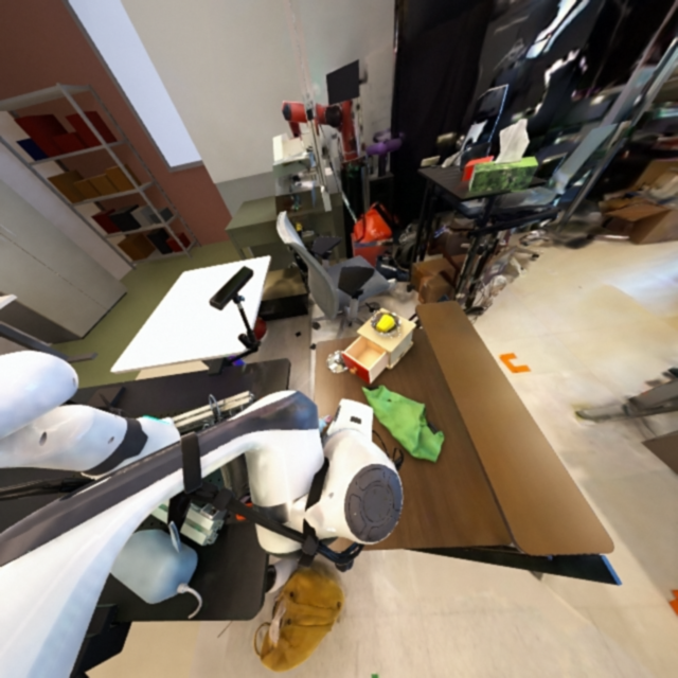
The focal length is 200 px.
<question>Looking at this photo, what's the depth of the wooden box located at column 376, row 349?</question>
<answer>The z-distance from the camera to the wooden box located at column 376, row 349 is 763 mm.</answer>
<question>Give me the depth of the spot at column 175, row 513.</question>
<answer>The range from the camera to the spot at column 175, row 513 is 423 mm.</answer>
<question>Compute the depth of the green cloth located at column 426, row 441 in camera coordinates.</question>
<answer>The depth of the green cloth located at column 426, row 441 is 571 mm.</answer>
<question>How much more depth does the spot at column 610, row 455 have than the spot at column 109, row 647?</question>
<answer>The range offset of the spot at column 610, row 455 beyond the spot at column 109, row 647 is 625 mm.</answer>
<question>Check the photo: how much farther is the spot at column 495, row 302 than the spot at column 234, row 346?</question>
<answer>The spot at column 495, row 302 sits deeper in the scene than the spot at column 234, row 346, by 864 mm.</answer>
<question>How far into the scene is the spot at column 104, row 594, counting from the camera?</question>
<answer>From the look of it, the spot at column 104, row 594 is 439 mm from the camera.</answer>
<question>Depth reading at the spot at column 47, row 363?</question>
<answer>The spot at column 47, row 363 is at a depth of 315 mm.</answer>
